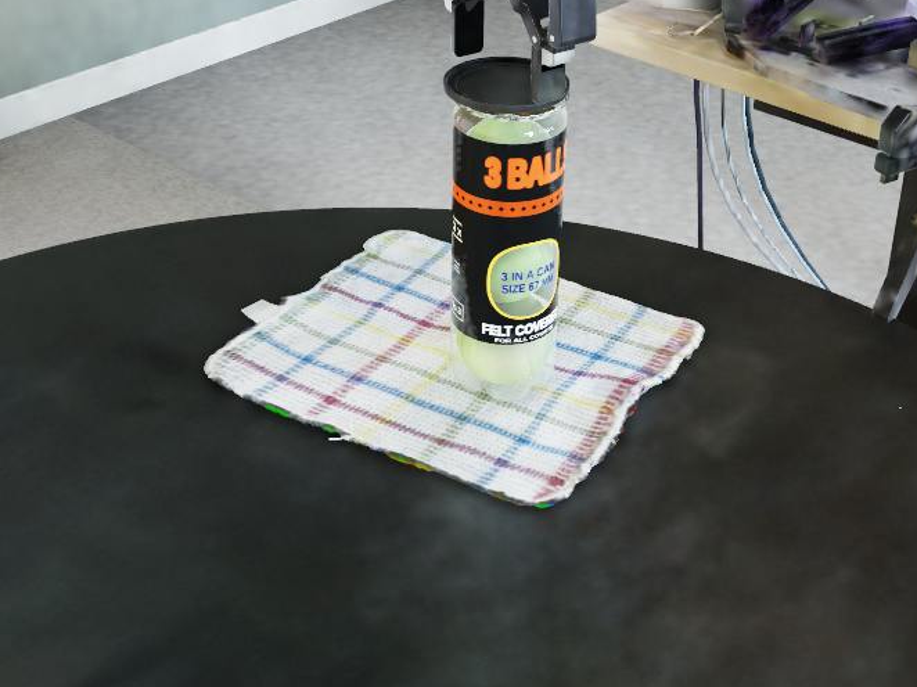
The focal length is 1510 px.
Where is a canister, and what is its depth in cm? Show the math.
Location: (504, 322)
Opposite edges: (451, 245), (560, 247)
Apparent size = √((560 − 451)² + (247 − 245)²) = 109 px
Physical size ≈ 7.2 cm
Distance = focal length × physical size / apparent size = 1510 × 7.2 / 109 = 99.7 cm
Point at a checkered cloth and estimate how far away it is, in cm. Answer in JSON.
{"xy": [381, 320], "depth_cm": 112.6}
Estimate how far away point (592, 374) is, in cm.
106.3
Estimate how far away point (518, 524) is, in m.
0.930
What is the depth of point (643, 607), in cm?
86.7
